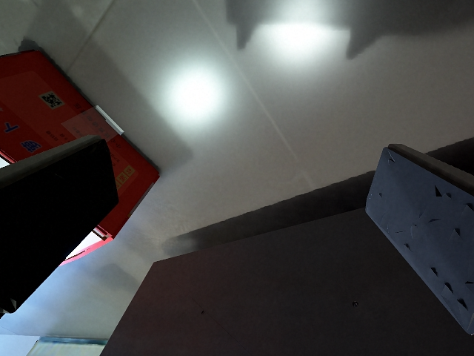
### For the spot at pixel (104, 21), what's the left/right correction for the gripper (inches)?
5.8 to the left

### What's the distance to the spot at pixel (440, 87) from the camera position (inches)? Just the number.
8.1

### Sideways, where's the spot at pixel (192, 38) compared to the fingertips (inches)?
2.1 to the left

### Is the spot at pixel (440, 87) leftward or rightward of the gripper?
right

### Tell me the up/down offset of the spot at pixel (104, 21) relative to the end effector's line of sight in the wrist image. (Unit: inches)
3.0 up

